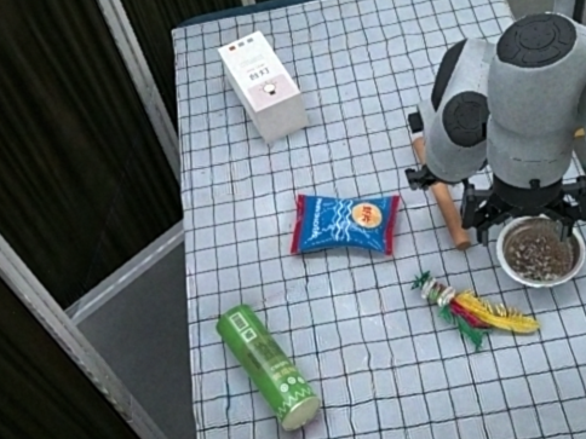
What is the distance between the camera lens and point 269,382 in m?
1.250

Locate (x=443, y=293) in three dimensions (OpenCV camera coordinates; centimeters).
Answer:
(23.6, 11.5, 131.1)

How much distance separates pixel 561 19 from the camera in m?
0.754

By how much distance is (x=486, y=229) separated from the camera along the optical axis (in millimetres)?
991

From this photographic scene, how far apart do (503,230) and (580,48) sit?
0.623 meters

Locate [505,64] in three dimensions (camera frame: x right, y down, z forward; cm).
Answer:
(19.5, -14.2, 75.7)

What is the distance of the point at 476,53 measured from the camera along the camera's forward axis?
3.620 ft

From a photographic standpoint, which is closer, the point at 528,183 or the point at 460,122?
the point at 528,183

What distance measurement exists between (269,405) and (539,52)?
0.718m

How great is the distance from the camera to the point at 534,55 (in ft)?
2.431

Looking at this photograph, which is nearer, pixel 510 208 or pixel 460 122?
pixel 510 208

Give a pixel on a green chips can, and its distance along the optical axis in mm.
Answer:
(266,360), 1266 mm

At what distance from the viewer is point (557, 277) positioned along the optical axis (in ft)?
4.309

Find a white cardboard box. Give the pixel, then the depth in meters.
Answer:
[279, 102], 1.531 meters

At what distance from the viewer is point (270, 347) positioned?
4.208ft

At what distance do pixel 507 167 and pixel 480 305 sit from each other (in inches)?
19.39

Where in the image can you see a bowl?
(566, 261)

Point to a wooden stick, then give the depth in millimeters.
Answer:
(453,225), 1389 millimeters

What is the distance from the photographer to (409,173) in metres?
1.295

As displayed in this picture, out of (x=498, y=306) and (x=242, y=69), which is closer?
(x=498, y=306)

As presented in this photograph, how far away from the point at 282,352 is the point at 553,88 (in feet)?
2.212

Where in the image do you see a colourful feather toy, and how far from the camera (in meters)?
(471, 304), 1.308 meters
